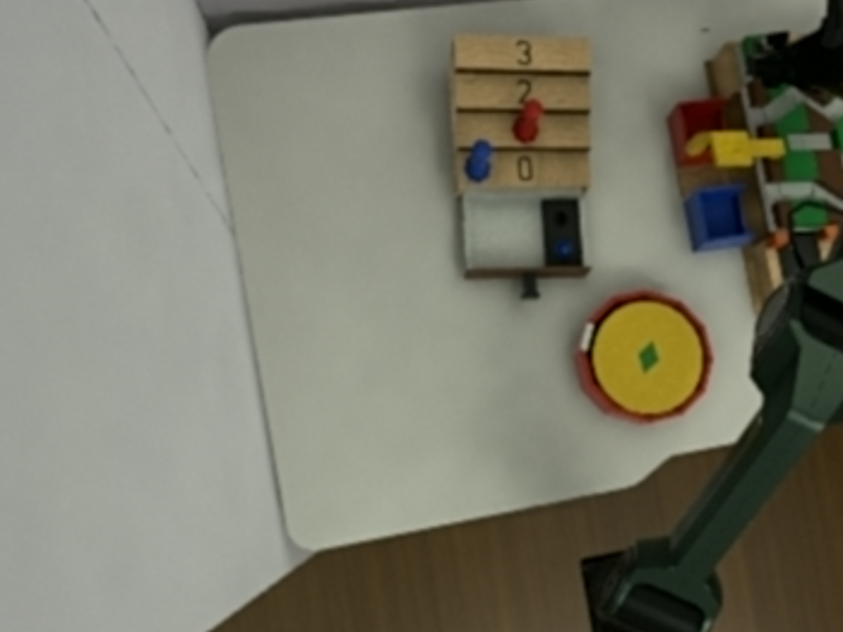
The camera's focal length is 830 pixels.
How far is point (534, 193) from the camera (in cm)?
93.6
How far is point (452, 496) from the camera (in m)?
0.919
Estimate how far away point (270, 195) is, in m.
0.916
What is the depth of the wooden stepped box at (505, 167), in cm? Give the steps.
Real span ≈ 15.2 cm
Edge pixels: (454, 167), (590, 167)
Span in the image = 590 - 454 = 136 px
Depth = focal length * real span / span in the image = 830 * 15.2 / 136 = 92.8 cm
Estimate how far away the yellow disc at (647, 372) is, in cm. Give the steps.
Real span ≈ 12.4 cm
Edge pixels: (647, 302), (647, 412)
Span in the image = 412 - 302 = 110 px
Depth = focal length * real span / span in the image = 830 * 12.4 / 110 = 93.6 cm
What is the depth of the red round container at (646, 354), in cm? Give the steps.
Real span ≈ 15.4 cm
Edge pixels: (595, 405), (691, 310)
Span in the image = sqrt((691 - 595)^2 + (405 - 310)^2) = 135 px
Depth = focal length * real span / span in the image = 830 * 15.4 / 135 = 94.7 cm
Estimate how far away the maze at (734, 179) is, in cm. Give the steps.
Real span ≈ 12.4 cm
Edge pixels: (679, 191), (785, 170)
Span in the image = sqrt((785 - 679)^2 + (191 - 170)^2) = 108 px
Depth = focal length * real span / span in the image = 830 * 12.4 / 108 = 95.3 cm
